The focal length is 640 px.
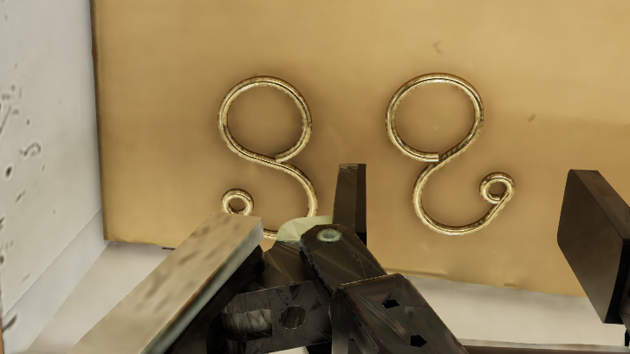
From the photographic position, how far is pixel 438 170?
0.826 feet

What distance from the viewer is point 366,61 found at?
23.2 cm

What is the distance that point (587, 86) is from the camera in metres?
0.23

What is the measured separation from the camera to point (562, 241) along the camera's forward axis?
16.5 centimetres

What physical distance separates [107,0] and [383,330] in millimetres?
180

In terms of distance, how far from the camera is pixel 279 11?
0.740ft

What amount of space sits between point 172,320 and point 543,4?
17.7cm

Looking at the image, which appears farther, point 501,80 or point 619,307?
point 501,80

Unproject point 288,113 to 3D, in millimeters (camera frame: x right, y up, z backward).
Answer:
(-10, 24, -244)

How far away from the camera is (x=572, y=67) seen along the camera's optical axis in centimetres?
22.8

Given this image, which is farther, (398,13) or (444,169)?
(444,169)

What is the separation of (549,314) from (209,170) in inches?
6.16

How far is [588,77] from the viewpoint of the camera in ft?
0.75

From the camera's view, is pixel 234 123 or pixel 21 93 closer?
pixel 21 93

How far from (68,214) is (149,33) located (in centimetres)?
7.2

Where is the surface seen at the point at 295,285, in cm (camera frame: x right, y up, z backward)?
(-0.4, -2.0, -11.9)

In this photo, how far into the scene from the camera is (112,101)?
0.24m
